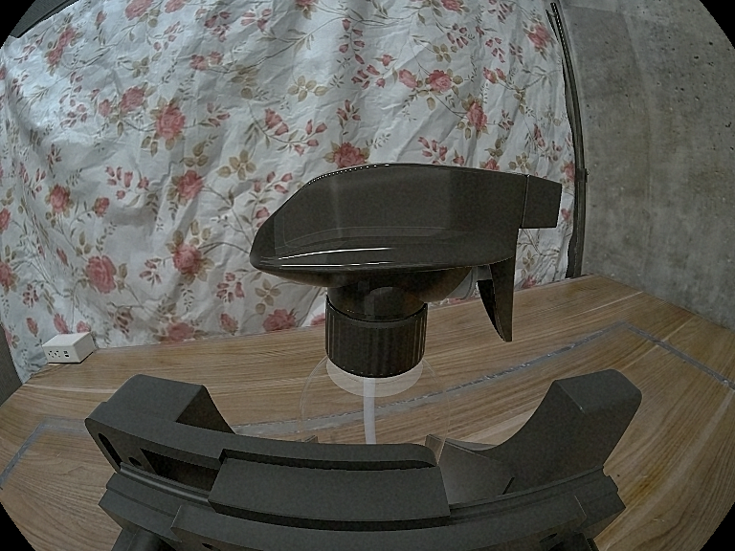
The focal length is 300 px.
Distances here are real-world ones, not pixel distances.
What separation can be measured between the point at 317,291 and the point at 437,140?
1.215ft

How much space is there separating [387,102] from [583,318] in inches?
21.81

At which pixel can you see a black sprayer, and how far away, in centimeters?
[377,218], 7.2 centimeters

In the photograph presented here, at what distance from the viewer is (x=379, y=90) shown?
48.4cm

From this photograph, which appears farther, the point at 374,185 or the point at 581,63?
the point at 581,63

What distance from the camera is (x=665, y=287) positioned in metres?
0.45

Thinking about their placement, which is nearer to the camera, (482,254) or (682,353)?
(482,254)

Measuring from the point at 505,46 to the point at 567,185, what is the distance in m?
0.38

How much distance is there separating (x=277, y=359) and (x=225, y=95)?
458 millimetres

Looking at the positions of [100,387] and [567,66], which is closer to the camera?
[100,387]

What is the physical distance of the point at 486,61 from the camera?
1.647 ft

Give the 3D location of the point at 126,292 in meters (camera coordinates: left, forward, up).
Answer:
(0.458, 0.436, -0.032)

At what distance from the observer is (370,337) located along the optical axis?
0.08 m

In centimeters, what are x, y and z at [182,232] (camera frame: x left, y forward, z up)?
(32.1, 44.4, 7.4)

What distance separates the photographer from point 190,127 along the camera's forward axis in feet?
1.29

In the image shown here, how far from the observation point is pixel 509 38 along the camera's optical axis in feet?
1.60

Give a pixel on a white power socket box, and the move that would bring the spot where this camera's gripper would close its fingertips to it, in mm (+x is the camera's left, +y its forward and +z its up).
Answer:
(63, 345), offset (662, 251, -65)

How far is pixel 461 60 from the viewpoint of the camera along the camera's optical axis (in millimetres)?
478

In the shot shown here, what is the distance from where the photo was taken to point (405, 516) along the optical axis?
0.084 feet
